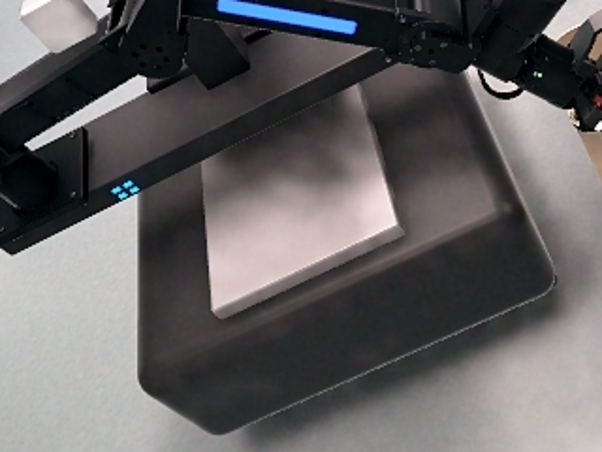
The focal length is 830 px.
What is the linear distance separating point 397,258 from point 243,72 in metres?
0.29

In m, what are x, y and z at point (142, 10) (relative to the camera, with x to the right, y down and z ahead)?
(-0.132, -0.182, 0.716)

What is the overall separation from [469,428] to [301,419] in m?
0.25

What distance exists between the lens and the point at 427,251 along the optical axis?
35.14 inches

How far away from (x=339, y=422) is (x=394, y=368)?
0.10 metres

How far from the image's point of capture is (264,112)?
93.9 centimetres

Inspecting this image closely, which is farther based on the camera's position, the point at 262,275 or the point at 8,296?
the point at 8,296

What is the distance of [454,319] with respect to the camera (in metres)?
0.97

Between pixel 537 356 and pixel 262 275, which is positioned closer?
pixel 262 275

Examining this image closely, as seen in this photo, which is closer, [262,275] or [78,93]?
[78,93]

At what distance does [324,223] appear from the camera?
3.130 ft

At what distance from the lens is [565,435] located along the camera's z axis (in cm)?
94.6

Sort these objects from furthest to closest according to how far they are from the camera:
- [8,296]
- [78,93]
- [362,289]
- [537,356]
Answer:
[8,296]
[537,356]
[362,289]
[78,93]

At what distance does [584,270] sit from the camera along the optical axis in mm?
1056

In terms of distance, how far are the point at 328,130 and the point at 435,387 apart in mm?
360

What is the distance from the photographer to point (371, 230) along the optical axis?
35.89 inches

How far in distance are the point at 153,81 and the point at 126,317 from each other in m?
0.54

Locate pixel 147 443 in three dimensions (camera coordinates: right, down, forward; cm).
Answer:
(-22.2, 32.0, 126.6)

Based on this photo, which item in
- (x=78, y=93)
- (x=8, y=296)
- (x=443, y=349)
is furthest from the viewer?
(x=8, y=296)

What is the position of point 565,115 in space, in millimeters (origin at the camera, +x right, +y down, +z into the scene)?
(403, -168, 1220)

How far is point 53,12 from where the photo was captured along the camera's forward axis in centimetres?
64.2

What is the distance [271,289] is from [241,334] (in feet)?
0.20

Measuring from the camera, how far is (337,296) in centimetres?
92.4
